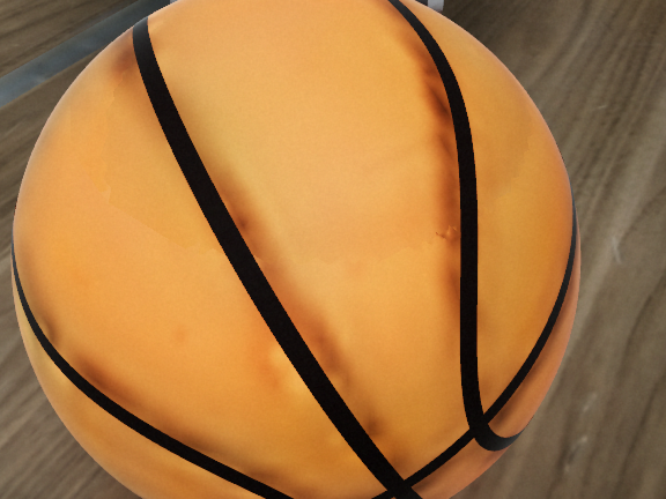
Can you measure the spot at pixel (x=507, y=372) to the spot at pixel (x=528, y=471) in centimeters? Answer: 9.1 centimetres
Can you measure the spot at pixel (x=367, y=174) to the spot at pixel (x=28, y=120) in centimeters? Answer: 22.9 centimetres
Can you measure the spot at pixel (x=390, y=151) to the spot at pixel (x=345, y=426) in centimeters? Answer: 4.0 centimetres
The spot at pixel (x=507, y=372) — depth in centimeters? Answer: 9.8 centimetres
Tell me which of the spot at pixel (x=367, y=174) and the spot at pixel (x=28, y=120) is more distant from the lens. Answer: the spot at pixel (x=28, y=120)
For the spot at pixel (x=528, y=471) and the spot at pixel (x=390, y=151), how much farther from the camera is the first in centimeters? Answer: 8.6 centimetres
I'd like the distance from the camera to the spot at pixel (x=345, y=426). Give it in centimeters. Answer: 9.0 centimetres
What's the z-distance of the spot at pixel (x=389, y=369) from the camera in centimeters? Answer: 8.8 centimetres
